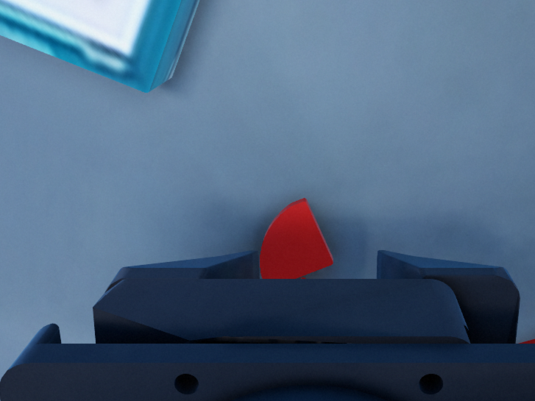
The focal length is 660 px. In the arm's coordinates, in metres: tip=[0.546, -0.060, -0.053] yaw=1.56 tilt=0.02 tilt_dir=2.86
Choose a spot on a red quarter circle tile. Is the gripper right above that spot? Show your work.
Red quarter circle tile: pixel (294, 238)
Where the gripper would land: (318, 253)
Gap right in the image ≈ -0.008 m
Gap up in the image ≈ 0.005 m
Image right, in the arm's axes = (cos(yaw), sin(yaw)) = (cos(1.56), sin(1.56)) = (0.011, 1.000)
Image up, in the arm's axes = (-sin(yaw), cos(yaw)) = (-1.000, 0.011)
Move = gap right * image right + gap up * image up = -0.008 * (0.011, 1.000) + 0.005 * (-1.000, 0.011) = (-0.005, -0.008) m
Goal = tip + move = (0.546, -0.060) + (-0.005, -0.008) = (0.541, -0.068) m
Distance to move = sqrt((-0.005)^2 + (-0.008)^2) = 0.009 m
Lined up (within 0.02 m)? 0.009 < 0.02, so yes
